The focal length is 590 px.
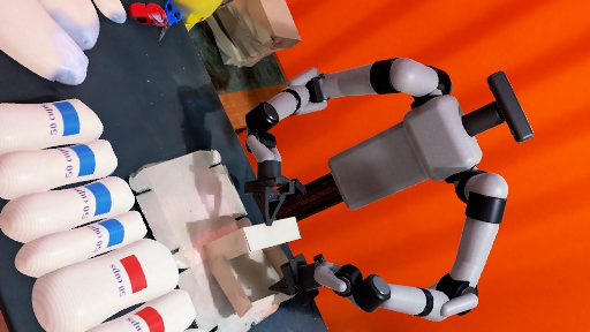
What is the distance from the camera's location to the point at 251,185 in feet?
4.37

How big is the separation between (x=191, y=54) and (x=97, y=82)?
1.121 feet

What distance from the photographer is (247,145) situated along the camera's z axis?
1369mm

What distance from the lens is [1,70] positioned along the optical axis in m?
1.14

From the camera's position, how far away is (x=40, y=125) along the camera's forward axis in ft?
3.55

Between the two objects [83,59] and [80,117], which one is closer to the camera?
[80,117]

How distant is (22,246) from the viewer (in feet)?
3.41

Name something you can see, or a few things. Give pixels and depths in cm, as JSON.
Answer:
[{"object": "flattened cardboard box", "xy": [256, 277], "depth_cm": 139.7}]

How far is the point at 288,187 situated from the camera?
4.325 feet

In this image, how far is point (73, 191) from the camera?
1089 mm

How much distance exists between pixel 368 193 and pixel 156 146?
612mm

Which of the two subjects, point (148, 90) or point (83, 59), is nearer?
point (83, 59)

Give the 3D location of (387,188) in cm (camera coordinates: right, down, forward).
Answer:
(25.5, 6.2, 161.2)

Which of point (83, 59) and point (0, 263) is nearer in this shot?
point (0, 263)

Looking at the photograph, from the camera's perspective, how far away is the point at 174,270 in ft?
3.88

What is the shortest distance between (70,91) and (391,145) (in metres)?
0.82

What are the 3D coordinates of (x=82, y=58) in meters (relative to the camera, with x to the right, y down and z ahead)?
(-0.448, -0.227, 1.236)

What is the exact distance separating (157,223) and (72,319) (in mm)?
316
